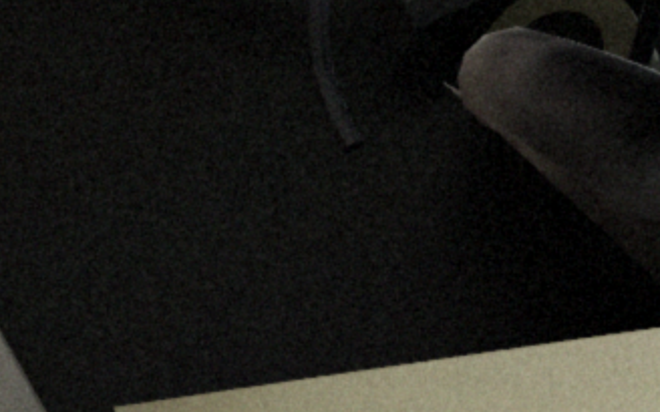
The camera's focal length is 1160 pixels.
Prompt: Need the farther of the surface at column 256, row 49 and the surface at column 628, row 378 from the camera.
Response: surface at column 256, row 49

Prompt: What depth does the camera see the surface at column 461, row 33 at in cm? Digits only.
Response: 30.9

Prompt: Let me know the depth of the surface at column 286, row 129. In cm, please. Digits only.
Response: 29.0

